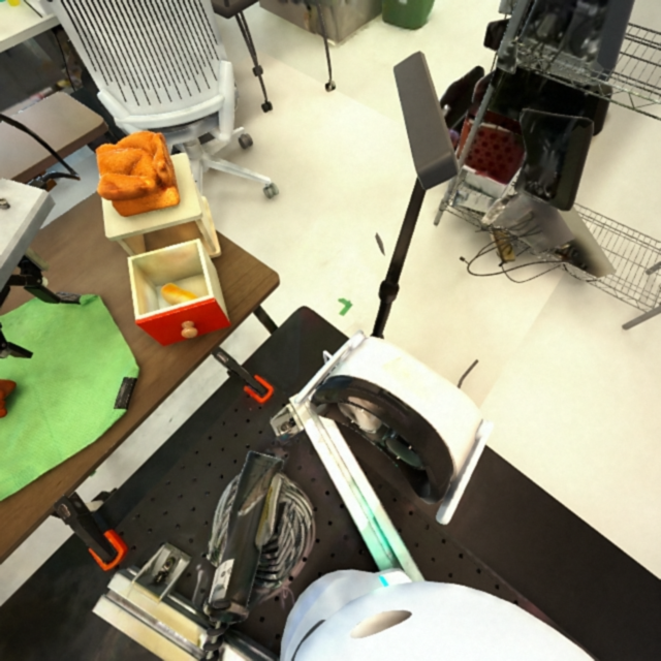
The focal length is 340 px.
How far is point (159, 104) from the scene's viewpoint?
1111 millimetres

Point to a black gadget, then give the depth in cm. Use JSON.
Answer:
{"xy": [228, 549], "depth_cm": 38.7}

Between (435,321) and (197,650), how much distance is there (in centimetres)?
122.3

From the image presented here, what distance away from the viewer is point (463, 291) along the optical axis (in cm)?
143.3

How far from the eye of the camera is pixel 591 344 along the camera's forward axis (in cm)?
134.2

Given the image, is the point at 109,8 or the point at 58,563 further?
the point at 109,8

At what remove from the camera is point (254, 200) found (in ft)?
5.32

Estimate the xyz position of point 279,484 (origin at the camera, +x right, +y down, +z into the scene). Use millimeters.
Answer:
(-64, 194, 421)

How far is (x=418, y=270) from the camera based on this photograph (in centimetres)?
147.4

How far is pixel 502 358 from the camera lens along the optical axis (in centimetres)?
131.2

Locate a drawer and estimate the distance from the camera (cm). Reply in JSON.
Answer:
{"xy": [197, 268], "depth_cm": 59.1}

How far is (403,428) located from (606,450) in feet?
4.18

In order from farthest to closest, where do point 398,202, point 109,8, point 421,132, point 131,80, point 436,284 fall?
point 398,202
point 436,284
point 131,80
point 109,8
point 421,132

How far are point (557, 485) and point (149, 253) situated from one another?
1372mm

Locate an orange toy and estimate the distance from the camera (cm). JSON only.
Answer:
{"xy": [127, 170], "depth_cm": 50.2}

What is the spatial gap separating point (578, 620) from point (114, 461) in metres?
1.28

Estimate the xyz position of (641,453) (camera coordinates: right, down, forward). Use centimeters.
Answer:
(109.3, 43.3, 117.6)

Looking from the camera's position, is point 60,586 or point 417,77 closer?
point 417,77

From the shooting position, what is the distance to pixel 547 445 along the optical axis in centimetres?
118.3

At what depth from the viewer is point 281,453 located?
0.47m
